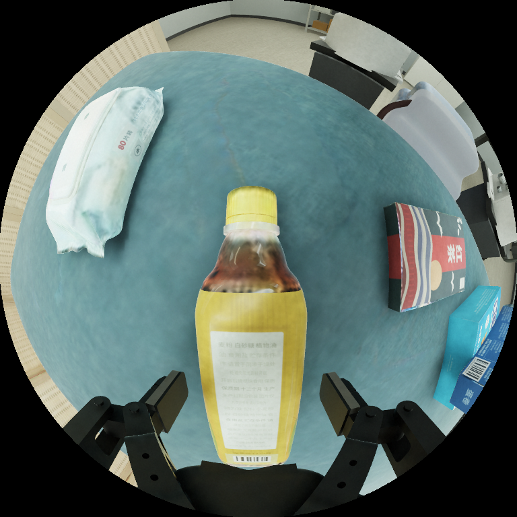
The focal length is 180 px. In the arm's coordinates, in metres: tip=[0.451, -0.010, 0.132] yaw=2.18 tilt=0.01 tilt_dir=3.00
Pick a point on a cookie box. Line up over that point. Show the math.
Cookie box: at (452, 316)
Where the gripper would land: (254, 358)
Offset right in the picture ≈ 0.259 m
Offset up in the picture ≈ 0.004 m
Picture right, in the arm's axes = (cos(yaw), sin(yaw)) = (cos(2.18), sin(2.18)) = (-0.572, 0.820)
Picture up, in the arm's axes = (-sin(yaw), cos(yaw)) = (-0.820, -0.572)
Move = offset right · picture right + offset up · picture up = 0.259 · (-0.572, 0.820) + 0.004 · (-0.820, -0.572) = (-0.151, 0.210) m
Goal = tip + move = (0.451, -0.010) + (-0.151, 0.210) = (0.300, 0.200) m
Length of the move = √((-0.151)² + 0.210²) = 0.259 m
Already lined up (within 0.02 m)? 0.259 ≥ 0.02, so no
